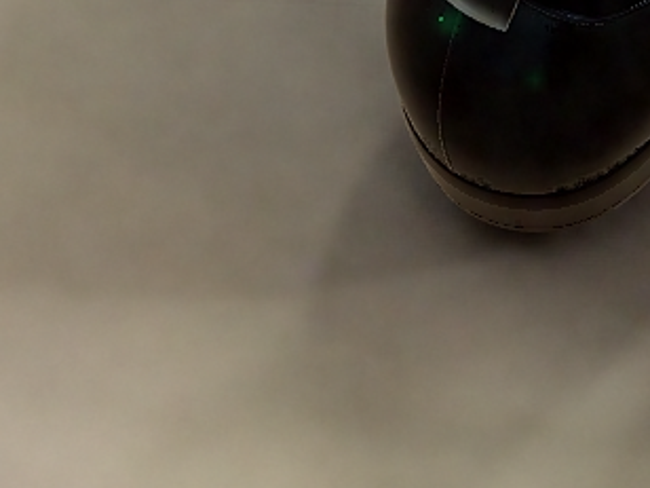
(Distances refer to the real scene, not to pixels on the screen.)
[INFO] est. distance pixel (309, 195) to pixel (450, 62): 8.2 cm
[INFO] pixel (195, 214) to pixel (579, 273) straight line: 9.2 cm
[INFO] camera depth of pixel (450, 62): 93.1 cm
